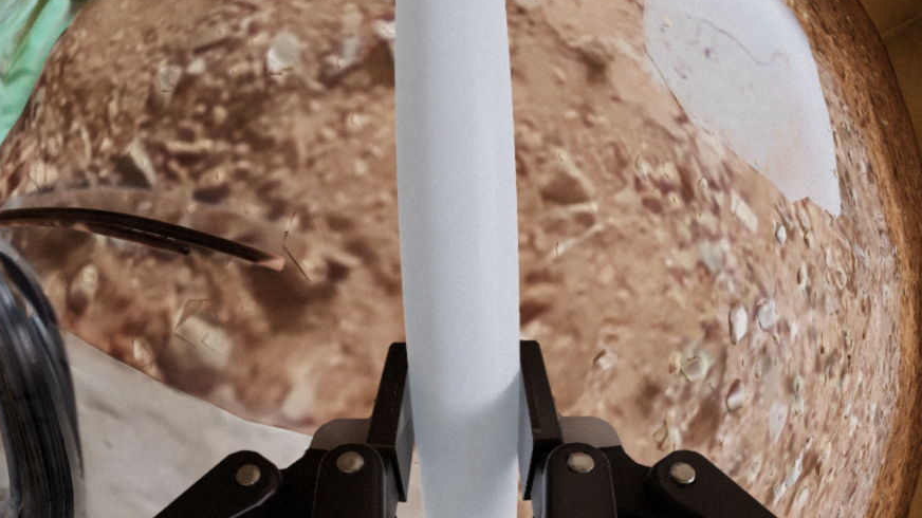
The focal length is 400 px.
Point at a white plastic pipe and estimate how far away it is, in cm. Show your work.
Pixel: (462, 512)
Endpoints: (400, 254), (518, 250)
Apparent span = sqrt((518 - 400)**2 + (254 - 250)**2) = 118 px
Real span ~ 2.5 cm
Depth = focal length * real span / apparent span = 400 * 2.5 / 118 = 8.5 cm
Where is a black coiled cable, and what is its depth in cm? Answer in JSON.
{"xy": [38, 430], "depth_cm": 15.6}
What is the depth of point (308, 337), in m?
0.264
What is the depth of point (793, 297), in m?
0.403
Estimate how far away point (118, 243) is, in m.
0.219
